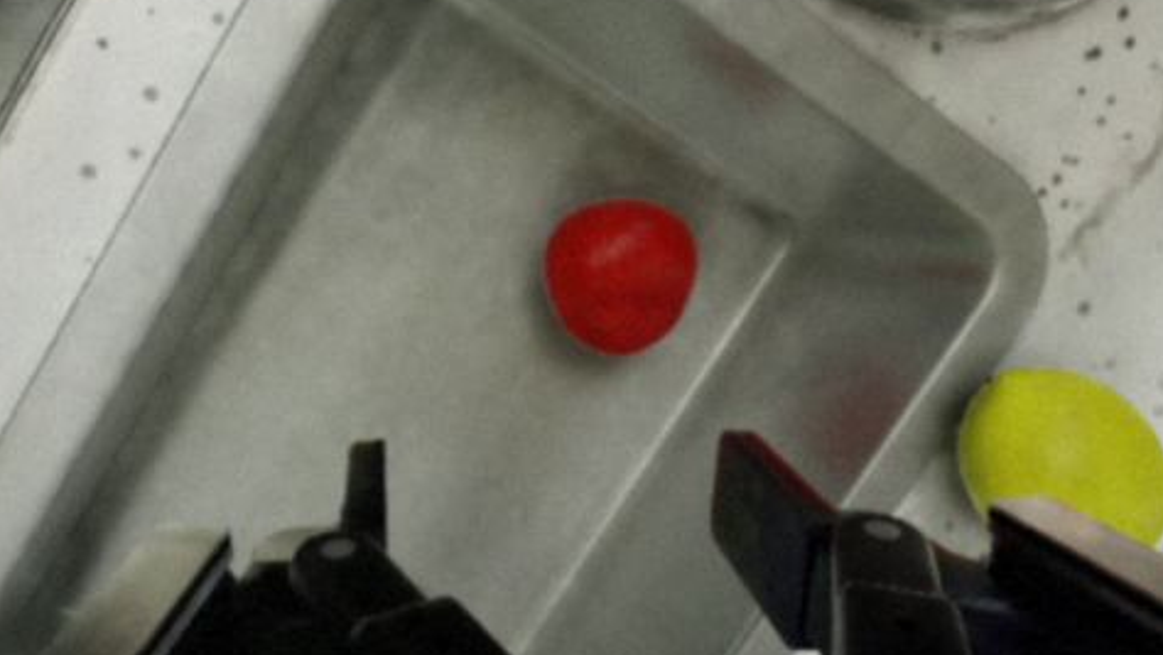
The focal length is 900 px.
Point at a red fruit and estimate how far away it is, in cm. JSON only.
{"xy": [594, 275], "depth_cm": 23.0}
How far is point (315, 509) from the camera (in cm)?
26.4
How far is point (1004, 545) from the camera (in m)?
0.116
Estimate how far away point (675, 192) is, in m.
0.260
